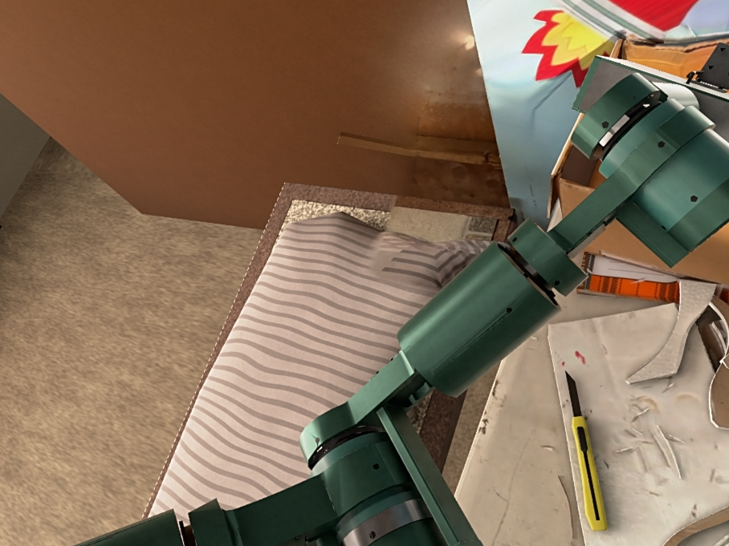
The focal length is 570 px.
For this image, determine the depth of point (600, 324). Measure in cm. -> 70.7cm
Figure out whether the curved scrap located at (693, 528) or point (543, 320) is nearer the camera. -> point (543, 320)
Out of the yellow craft knife located at (580, 434) and point (615, 104), which is closer in? -> point (615, 104)
What's the camera-distance offset of point (391, 349) beyond point (517, 328) (cm)? -> 56.0cm
What depth would a depth sensor at the camera report for point (371, 248) (cm)? -> 101.9cm
How far is the yellow craft knife located at (580, 434) from the curved scrap located at (693, 528) (cm)? -> 13.5cm
What's the range from the camera to point (399, 149) (cm)? -> 131.7cm
